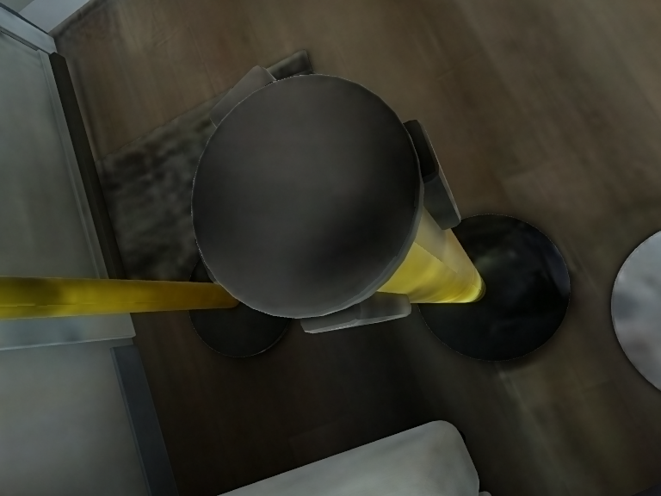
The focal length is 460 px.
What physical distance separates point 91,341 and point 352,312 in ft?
4.195

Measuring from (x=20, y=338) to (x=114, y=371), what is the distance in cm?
27.6

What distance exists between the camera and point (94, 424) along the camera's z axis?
3.644 ft

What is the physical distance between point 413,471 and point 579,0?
1043 millimetres

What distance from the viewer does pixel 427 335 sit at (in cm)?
105.8

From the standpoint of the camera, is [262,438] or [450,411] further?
[262,438]

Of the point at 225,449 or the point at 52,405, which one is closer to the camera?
the point at 52,405

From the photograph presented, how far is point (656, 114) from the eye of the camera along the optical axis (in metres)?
0.951

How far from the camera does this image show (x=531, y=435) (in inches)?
37.96

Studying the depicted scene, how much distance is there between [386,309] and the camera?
0.510 feet

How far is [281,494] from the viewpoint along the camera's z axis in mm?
825

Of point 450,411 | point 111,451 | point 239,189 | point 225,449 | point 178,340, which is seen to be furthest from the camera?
point 178,340

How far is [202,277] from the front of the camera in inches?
48.61

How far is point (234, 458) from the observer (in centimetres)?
118.9

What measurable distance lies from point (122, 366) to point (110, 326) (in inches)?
4.46

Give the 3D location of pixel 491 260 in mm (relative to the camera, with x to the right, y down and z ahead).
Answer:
(342, 27, 979)

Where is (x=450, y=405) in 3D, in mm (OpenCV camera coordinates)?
(268, 350, 1025)
